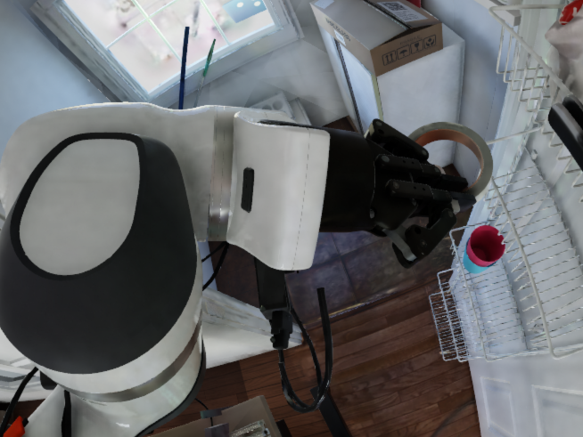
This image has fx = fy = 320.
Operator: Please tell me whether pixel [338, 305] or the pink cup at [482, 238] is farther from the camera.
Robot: pixel [338, 305]
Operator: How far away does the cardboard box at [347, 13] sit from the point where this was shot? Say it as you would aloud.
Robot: ninety-five centimetres
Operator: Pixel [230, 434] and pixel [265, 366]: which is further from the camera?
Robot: pixel [265, 366]
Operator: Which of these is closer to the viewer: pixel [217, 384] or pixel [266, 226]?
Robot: pixel [266, 226]
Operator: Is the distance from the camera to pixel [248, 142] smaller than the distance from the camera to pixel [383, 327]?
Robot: yes
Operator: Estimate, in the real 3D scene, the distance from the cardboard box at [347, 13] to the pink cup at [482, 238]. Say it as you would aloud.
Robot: eighty-seven centimetres
